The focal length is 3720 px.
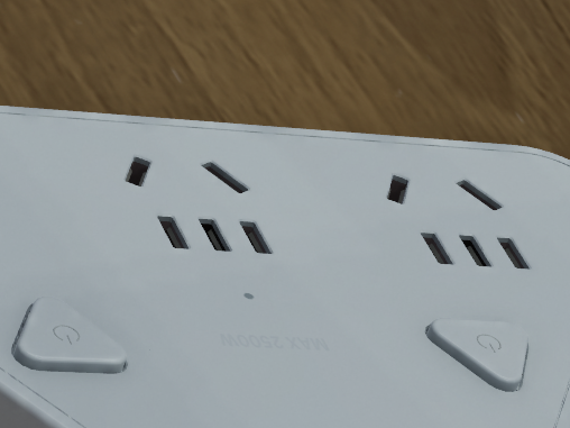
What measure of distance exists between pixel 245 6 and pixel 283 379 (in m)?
0.130

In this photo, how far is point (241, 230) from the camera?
518 mm

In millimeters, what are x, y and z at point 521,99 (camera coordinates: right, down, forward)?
(39, -19, 620)

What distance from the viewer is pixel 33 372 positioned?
18.64 inches

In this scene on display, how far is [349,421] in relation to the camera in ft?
1.599

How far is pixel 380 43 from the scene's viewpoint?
0.616 m

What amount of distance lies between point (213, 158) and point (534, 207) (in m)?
0.051

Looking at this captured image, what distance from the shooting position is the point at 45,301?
1.590 ft

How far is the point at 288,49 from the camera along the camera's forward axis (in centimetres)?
60.5

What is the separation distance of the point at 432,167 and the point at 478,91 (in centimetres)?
6.9

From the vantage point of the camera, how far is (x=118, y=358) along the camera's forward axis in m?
0.479

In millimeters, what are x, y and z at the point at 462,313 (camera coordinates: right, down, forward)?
(25, 14, 519)

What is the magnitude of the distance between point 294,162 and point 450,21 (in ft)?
0.315

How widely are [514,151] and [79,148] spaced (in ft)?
0.246

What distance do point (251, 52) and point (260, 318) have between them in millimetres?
108

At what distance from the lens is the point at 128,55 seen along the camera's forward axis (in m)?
0.589

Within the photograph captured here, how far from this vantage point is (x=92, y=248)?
502mm

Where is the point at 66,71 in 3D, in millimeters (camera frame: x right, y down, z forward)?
(-34, -22, 580)
